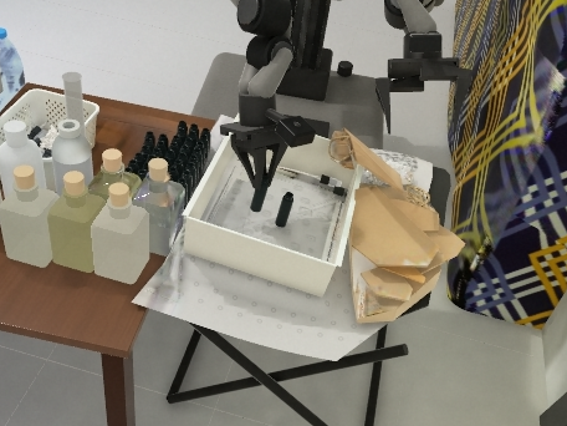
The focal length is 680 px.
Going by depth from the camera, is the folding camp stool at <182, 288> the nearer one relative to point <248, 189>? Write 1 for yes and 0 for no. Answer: 1
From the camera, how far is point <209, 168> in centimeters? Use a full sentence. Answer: In camera coordinates, point <209, 168> has a depth of 104.2 centimeters.
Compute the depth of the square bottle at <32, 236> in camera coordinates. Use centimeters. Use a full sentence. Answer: The distance between the camera and the square bottle at <32, 236> comes out to 95.8 centimeters.
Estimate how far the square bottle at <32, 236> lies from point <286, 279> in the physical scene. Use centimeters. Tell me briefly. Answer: Straight-line distance, point <286, 279> to the square bottle at <32, 236>: 36.6 centimeters.
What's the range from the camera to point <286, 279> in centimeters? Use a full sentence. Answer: The camera sees point <286, 279> at a depth of 100.4 centimeters.
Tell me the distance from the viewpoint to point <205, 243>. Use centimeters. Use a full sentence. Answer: Looking through the camera, point <205, 243> is about 98.8 centimeters away.
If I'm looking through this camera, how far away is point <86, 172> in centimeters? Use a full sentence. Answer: In this image, the depth of point <86, 172> is roughly 102.7 centimeters.
